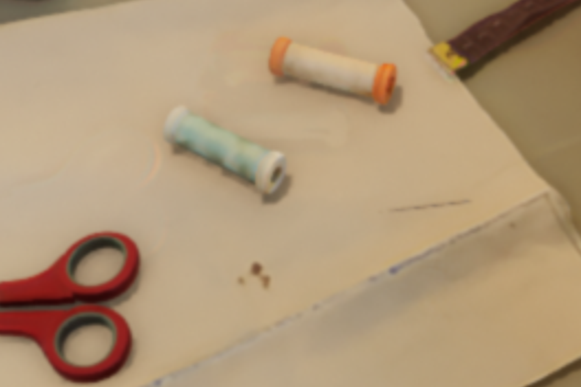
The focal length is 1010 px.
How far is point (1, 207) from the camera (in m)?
0.452
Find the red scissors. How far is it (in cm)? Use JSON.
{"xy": [3, 293], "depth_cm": 41.5}
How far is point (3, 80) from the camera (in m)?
0.501
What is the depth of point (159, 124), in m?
0.472
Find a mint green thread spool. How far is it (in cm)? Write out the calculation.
Pixel: (236, 155)
Edges: (167, 120), (282, 178)
Apparent size = √((282 − 167)² + (178 − 120)²) = 129 px
Physical size ≈ 5.8 cm
Distance = focal length × physical size / apparent size = 1010 × 5.8 / 129 = 45.4 cm
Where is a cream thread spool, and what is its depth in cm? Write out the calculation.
Pixel: (318, 69)
Edges: (270, 55), (393, 85)
Apparent size = √((393 − 270)² + (85 − 55)²) = 127 px
Physical size ≈ 5.9 cm
Distance = focal length × physical size / apparent size = 1010 × 5.9 / 127 = 46.9 cm
